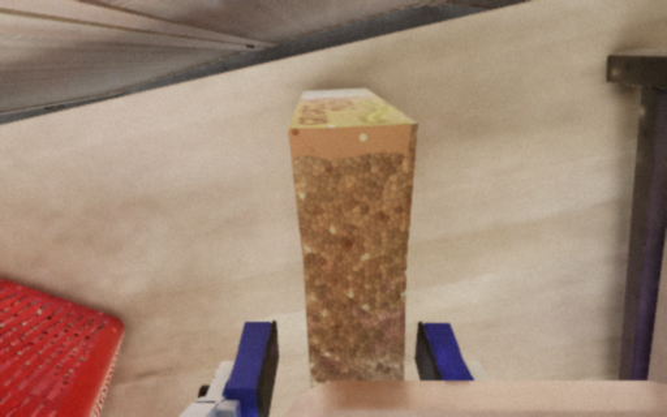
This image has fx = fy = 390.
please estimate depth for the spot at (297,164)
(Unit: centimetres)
I'd estimate 10.7 centimetres.

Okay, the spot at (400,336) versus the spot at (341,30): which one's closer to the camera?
I'd say the spot at (400,336).

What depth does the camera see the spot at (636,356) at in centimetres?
The camera is 23.9 centimetres from the spot at (636,356).

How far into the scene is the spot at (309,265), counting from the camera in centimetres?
11.8 centimetres.

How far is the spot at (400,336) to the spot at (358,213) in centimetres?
About 4.6 centimetres.

